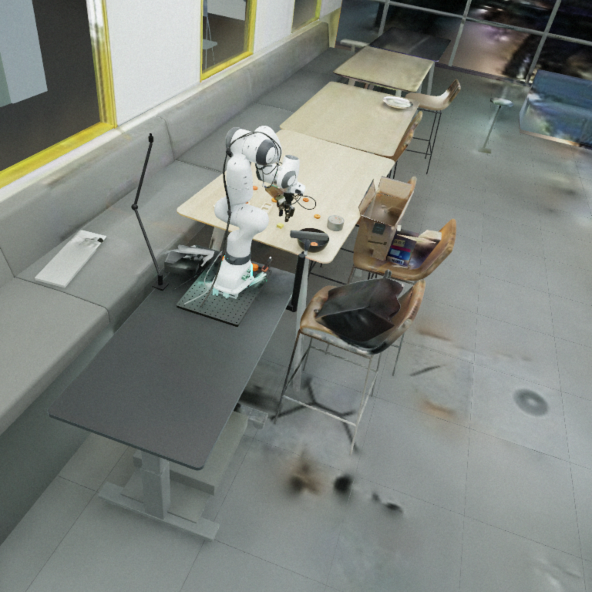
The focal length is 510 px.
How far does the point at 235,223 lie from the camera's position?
2244 millimetres

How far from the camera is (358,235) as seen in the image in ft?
10.112

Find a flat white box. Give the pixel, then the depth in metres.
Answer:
(76,247), 2.765 metres

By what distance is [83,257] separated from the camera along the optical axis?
8.859ft

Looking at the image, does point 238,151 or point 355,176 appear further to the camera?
point 355,176

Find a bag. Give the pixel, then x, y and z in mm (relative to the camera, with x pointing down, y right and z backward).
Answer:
(374, 314), at (88, 367, -2375)

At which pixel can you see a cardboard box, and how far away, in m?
(374, 228), 3.014 m

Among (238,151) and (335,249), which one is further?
(335,249)

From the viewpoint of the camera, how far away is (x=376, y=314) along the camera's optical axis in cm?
237.8

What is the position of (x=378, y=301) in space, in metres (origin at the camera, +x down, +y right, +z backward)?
(0.025, 0.406, -2.485)

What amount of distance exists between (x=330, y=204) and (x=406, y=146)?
1343 mm

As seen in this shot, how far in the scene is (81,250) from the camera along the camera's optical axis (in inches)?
108.17

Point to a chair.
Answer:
[399, 321]

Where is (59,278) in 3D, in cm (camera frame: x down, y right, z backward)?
(-8.7, -118.4, -254.0)

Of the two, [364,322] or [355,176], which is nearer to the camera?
[364,322]

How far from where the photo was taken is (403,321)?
7.712 ft

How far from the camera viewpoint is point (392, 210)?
10.742 feet

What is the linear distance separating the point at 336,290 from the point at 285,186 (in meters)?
0.646

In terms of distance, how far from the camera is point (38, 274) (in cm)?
255.3

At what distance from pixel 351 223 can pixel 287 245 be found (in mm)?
468

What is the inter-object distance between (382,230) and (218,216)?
3.719 feet
